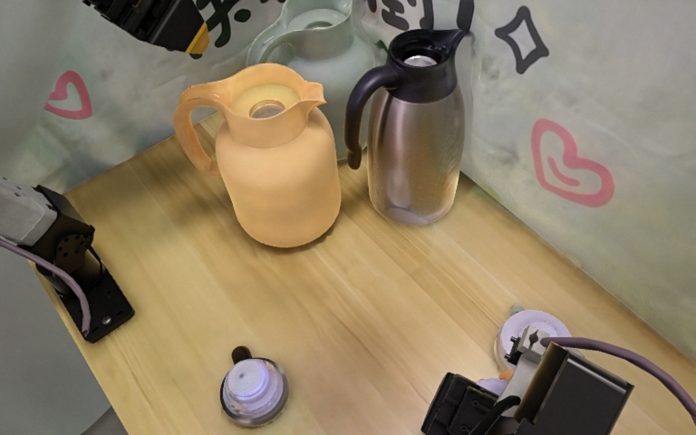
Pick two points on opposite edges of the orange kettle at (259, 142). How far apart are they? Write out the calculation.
Actual size: about 24.4 cm
Edge pixels: (236, 73), (295, 247)
Size in pixels = sqrt((295 - 236)^2 + (247 - 73)^2) = 184 px
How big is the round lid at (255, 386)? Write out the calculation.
Actual size: about 7.7 cm
Edge pixels: (243, 424), (265, 359)
Size in pixels = sqrt((265 - 243)^2 + (424 - 359)^2) = 69 px
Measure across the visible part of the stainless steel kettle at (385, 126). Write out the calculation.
Actual size: about 15.4 cm
Edge pixels: (343, 126), (464, 127)
Size in pixels = sqrt((464 - 343)^2 + (127 - 126)^2) = 121 px
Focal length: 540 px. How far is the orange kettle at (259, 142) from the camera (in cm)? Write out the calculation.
Depth = focal length * actual size / size in pixels = 540 * 24.4 / 184 = 71.6 cm
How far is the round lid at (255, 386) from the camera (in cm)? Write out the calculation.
Depth = focal length * actual size / size in pixels = 540 * 7.7 / 69 = 60.3 cm
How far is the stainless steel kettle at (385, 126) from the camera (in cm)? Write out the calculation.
Depth = focal length * actual size / size in pixels = 540 * 15.4 / 121 = 68.7 cm
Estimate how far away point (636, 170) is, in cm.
53.6
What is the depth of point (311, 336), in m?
0.696
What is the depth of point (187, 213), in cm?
82.4
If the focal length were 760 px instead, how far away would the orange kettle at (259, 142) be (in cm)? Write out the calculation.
Depth = focal length * actual size / size in pixels = 760 * 24.4 / 184 = 100.8 cm
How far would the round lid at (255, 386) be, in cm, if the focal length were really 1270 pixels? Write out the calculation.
Depth = focal length * actual size / size in pixels = 1270 * 7.7 / 69 = 141.7 cm
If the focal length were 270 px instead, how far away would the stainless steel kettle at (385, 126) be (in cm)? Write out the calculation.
Depth = focal length * actual size / size in pixels = 270 * 15.4 / 121 = 34.4 cm
